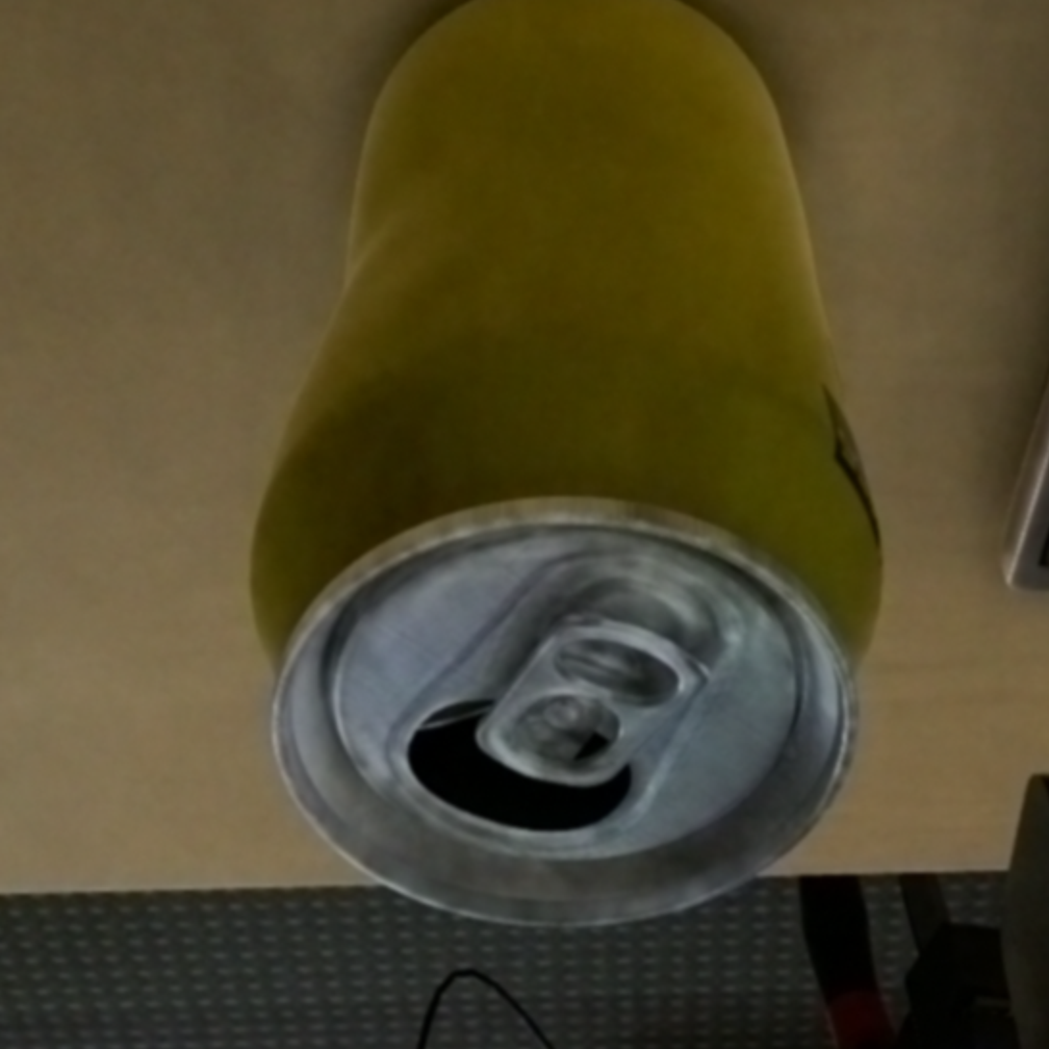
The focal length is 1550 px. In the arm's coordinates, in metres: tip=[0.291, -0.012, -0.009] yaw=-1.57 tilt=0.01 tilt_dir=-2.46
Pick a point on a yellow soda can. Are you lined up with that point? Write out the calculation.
Yellow soda can: at (580, 255)
Going straight down, the gripper lands at: (486, 657)
Gap right in the image ≈ 0.009 m
Gap up in the image ≈ 0.026 m
Image right, in the arm's axes = (cos(yaw), sin(yaw)) = (cos(-1.57), sin(-1.57)) = (0.001, -1.000)
Image up, in the arm's axes = (-sin(yaw), cos(yaw)) = (1.000, 0.001)
Move = gap right * image right + gap up * image up = 0.009 * (0.001, -1.000) + 0.026 * (1.000, 0.001) = (0.026, -0.009) m
New position = tip + move = (0.291, -0.012) + (0.026, -0.009) = (0.317, -0.021) m
Length of the move = sqrt(0.026^2 + (-0.009)^2) = 0.028 m
Lined up (within 0.02 m)? 0.028 >= 0.02, so no
